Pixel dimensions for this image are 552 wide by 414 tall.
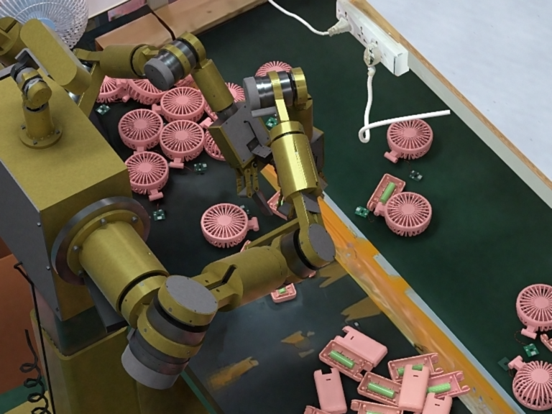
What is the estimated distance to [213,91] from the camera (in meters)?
3.161

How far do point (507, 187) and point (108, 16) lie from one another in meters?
1.735

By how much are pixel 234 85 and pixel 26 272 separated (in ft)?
2.537

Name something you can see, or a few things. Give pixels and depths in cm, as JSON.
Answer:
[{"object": "white cord", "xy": [422, 116], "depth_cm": 277.1}]

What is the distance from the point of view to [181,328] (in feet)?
8.539

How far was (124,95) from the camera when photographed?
359.9 cm

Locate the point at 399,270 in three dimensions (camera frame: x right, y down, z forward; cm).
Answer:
(23.9, 12.3, 331.6)

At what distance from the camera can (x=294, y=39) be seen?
373.2cm

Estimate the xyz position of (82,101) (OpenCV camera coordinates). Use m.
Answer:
(-0.373, -0.203, 3.299)

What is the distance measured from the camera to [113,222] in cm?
274.3

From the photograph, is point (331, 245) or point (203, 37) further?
point (203, 37)

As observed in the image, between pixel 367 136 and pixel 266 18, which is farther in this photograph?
pixel 266 18

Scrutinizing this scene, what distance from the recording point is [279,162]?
9.590 ft

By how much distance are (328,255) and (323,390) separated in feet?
1.153

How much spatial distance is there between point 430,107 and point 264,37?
413 millimetres

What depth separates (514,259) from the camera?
3327mm

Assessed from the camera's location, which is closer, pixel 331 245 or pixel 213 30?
pixel 331 245

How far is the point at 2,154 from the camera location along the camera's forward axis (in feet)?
9.120
